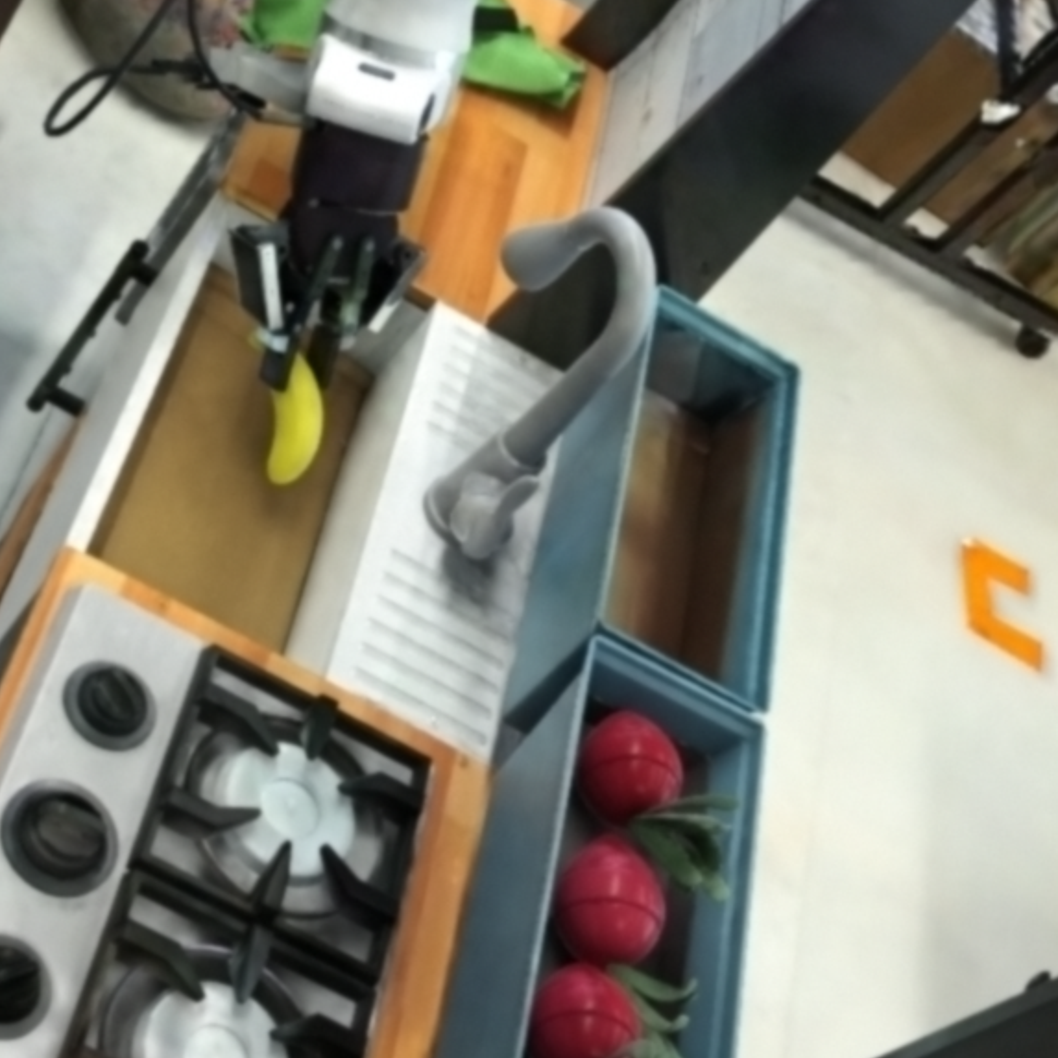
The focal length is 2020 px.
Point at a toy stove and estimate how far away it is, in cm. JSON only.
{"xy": [205, 909], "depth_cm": 95.6}
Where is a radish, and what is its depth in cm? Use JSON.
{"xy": [597, 1014], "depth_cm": 85.5}
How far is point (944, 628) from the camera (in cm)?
231.4
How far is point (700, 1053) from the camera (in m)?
0.887
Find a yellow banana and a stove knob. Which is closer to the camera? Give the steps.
Yellow banana: at (287, 462), depth ≈ 123.6 cm
Stove knob: at (8, 973), depth ≈ 88.1 cm
Comparison: 88.1 < 123.6
Answer: stove knob
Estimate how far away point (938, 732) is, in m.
2.206
